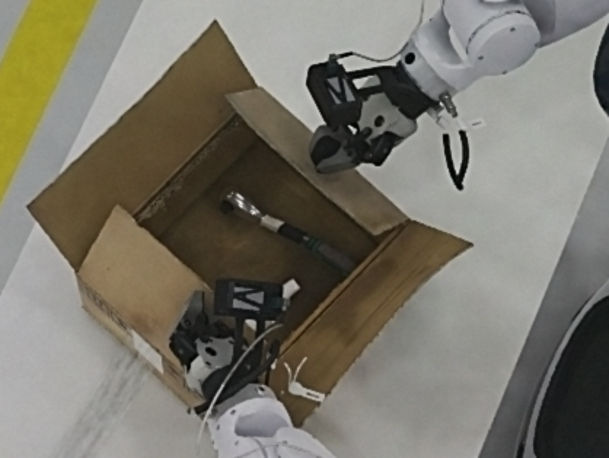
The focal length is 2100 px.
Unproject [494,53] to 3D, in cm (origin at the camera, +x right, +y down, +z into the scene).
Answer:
(19.5, -18.0, 217.2)

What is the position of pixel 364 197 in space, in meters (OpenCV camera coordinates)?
(0.067, -0.035, 2.331)

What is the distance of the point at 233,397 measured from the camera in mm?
2114

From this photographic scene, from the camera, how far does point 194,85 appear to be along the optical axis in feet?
7.675

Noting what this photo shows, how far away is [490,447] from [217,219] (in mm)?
764

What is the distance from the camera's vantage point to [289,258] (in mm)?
2509

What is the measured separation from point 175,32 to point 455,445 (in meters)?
0.611

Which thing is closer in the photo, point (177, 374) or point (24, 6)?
point (177, 374)

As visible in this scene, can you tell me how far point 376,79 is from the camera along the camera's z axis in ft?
7.413

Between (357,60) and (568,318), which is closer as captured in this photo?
(357,60)

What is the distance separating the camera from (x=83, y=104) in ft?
10.585

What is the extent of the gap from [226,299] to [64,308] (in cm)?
43.4

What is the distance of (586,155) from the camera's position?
2.567 meters

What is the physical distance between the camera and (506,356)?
249.2 centimetres

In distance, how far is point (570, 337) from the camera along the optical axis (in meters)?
2.872

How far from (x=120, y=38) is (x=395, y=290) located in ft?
3.670

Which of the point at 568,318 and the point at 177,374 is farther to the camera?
the point at 568,318
